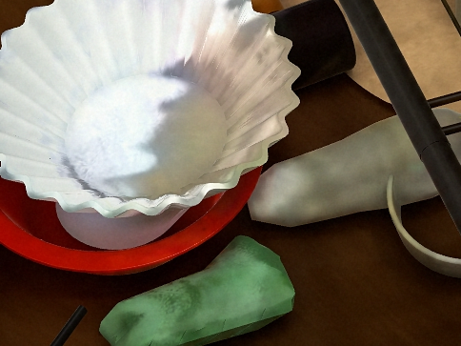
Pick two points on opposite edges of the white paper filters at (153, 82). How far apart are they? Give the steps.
True span: about 15.2 cm
Edge pixels: (7, 179), (260, 13)
Span in the image = sqrt((260 - 7)^2 + (179 - 13)^2) = 303 px
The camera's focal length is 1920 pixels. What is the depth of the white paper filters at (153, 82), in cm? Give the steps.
Depth = focal length * true span / span in the image = 1920 * 15.2 / 303 = 96.3 cm
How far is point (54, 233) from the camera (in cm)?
96.1
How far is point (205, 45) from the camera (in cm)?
96.8
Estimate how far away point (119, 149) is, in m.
0.947
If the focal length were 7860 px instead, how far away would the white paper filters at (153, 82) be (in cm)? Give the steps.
Depth = focal length * true span / span in the image = 7860 * 15.2 / 303 = 394.3 cm
